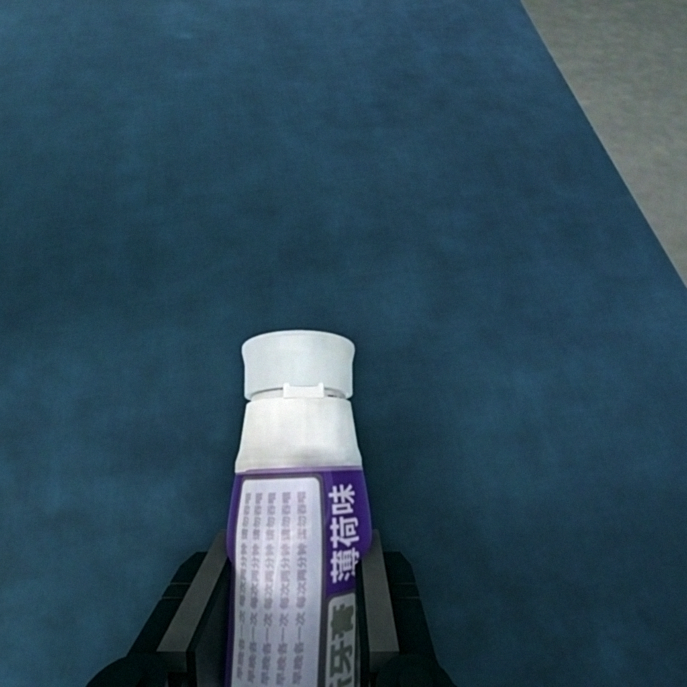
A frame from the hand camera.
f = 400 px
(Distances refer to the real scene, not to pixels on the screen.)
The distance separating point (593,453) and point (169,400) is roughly 145 millimetres.
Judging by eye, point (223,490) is 128 millimetres from the camera.
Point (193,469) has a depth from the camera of 130 millimetres.
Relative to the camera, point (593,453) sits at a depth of 133 millimetres.
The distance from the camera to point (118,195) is 173 millimetres.
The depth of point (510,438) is 135 millimetres.
